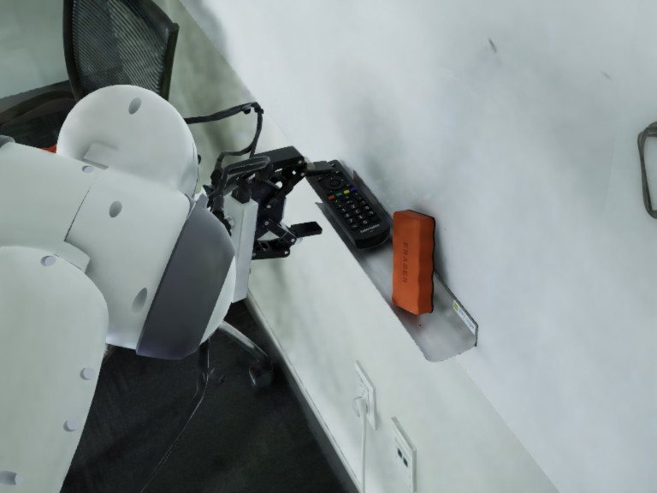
- max dimension of the orange eraser: 114 mm
- the orange eraser depth value: 1063 mm
- depth at the remote control @ <360, 211>: 1201 mm
